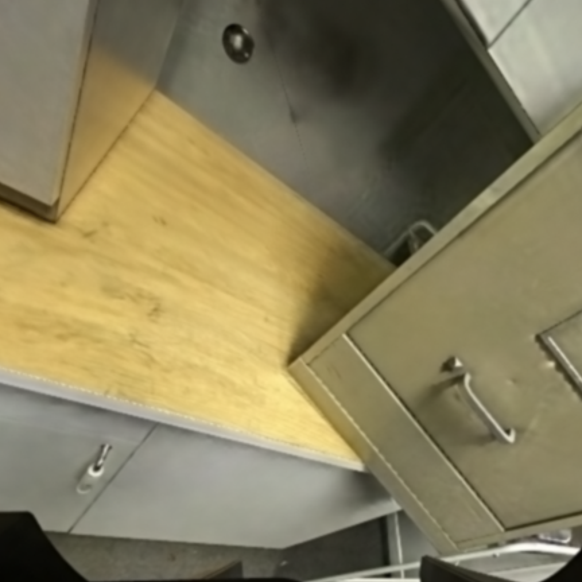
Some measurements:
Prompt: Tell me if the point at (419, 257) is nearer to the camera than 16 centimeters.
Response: nope

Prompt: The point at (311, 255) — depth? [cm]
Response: 77.4 centimeters

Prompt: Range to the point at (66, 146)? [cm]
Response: 41.1 centimeters

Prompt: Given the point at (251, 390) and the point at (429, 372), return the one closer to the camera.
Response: the point at (429, 372)

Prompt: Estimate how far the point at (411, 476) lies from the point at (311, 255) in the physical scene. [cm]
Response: 49.5 centimeters

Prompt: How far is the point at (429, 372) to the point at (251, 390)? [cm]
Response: 23.6 centimeters

